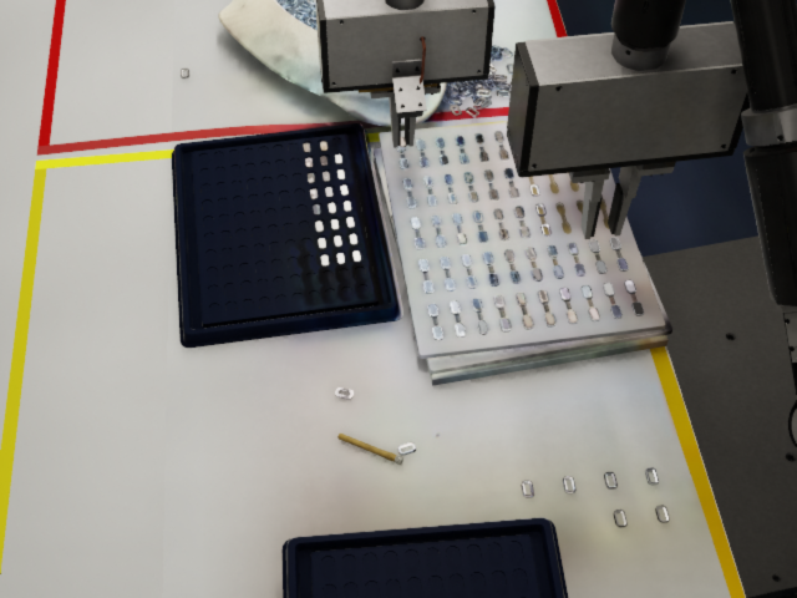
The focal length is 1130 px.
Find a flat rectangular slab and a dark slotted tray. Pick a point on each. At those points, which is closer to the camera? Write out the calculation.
Flat rectangular slab: at (521, 361), depth ≈ 100.2 cm
Dark slotted tray: at (237, 219), depth ≈ 110.8 cm
Depths: 100.2 < 110.8
Closer to the camera: flat rectangular slab
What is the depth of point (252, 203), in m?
1.12
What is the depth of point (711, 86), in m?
0.73
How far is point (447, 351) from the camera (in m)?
0.99
